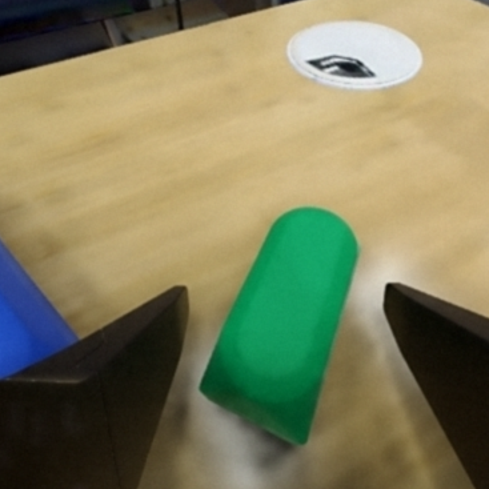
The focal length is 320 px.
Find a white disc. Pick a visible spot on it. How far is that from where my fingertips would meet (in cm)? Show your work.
Where the fingertips would meet: pixel (286, 302), depth ≈ 10.7 cm
White disc: pixel (365, 40), depth ≈ 23.4 cm
Ahead = object depth - fingertip depth = 23.4 - 10.7 = 12.7 cm
Right of the fingertips ≈ 7.3 cm
Down from the fingertips ≈ -15.8 cm
Total distance = sqrt(ahead^2 + right^2 + down^2) = sqrt(12.7^2 + 7.3^2 + (-15.8)^2) = 21.5 cm
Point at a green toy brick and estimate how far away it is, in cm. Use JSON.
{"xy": [275, 360], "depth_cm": 7.3}
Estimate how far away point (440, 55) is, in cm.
22.4
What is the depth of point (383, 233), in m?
0.139
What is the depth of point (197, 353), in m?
0.112
